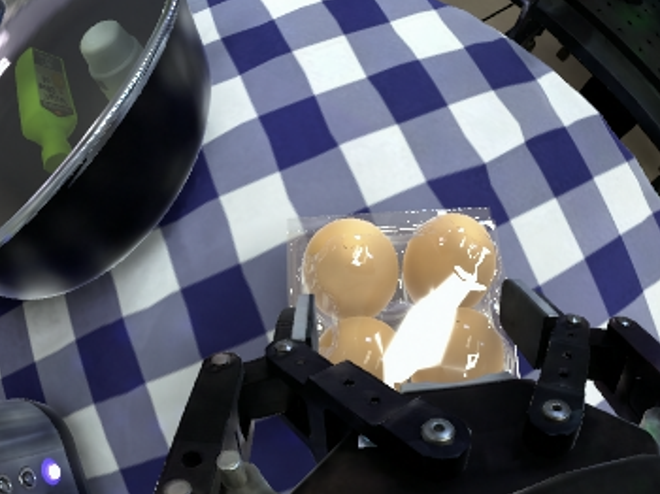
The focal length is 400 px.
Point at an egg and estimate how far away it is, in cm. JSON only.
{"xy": [353, 227], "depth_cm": 16.7}
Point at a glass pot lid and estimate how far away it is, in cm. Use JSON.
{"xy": [10, 110], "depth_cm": 12.2}
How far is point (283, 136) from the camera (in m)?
0.25
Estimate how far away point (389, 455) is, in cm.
7.4
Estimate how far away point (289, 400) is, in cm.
11.5
